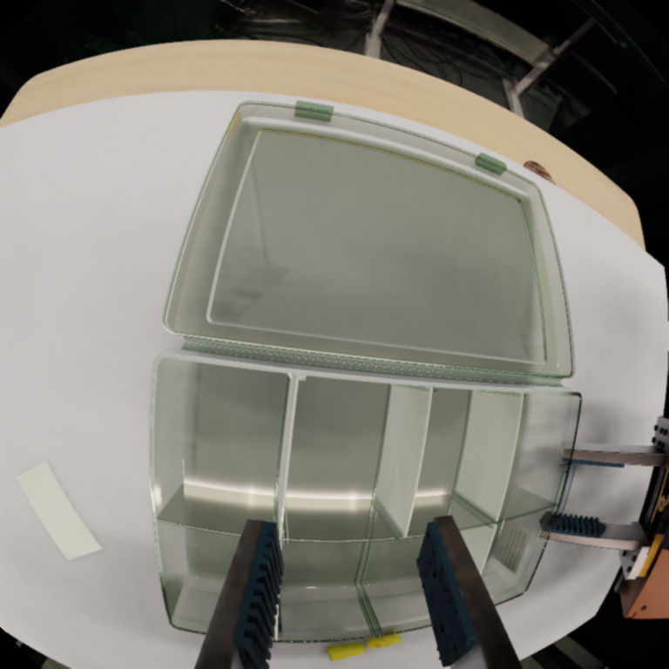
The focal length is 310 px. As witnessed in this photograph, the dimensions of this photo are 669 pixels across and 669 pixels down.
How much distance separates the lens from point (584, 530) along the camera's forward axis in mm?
110

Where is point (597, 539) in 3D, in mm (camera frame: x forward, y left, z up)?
(103, -155, -121)

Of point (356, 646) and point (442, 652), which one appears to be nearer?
point (442, 652)

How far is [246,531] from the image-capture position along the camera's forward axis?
72mm

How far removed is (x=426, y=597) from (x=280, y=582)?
1.78 inches

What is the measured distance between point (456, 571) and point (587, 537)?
14.3 centimetres

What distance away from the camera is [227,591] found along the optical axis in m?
0.05

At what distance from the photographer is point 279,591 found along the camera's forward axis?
69 mm

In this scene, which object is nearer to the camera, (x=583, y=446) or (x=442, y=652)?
(x=442, y=652)

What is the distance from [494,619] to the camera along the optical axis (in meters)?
0.04

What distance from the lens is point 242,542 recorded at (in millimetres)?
68

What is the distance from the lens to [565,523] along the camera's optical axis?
0.409 ft

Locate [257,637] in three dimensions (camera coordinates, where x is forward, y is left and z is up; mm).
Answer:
(42, 17, -66)

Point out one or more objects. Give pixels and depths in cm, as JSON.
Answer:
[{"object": "divider", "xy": [395, 499], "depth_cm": 11.6}, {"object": "yellow foam earplug", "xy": [337, 655], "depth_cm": 12.1}]

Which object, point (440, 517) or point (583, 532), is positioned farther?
point (583, 532)

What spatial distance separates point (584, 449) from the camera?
12.4 cm
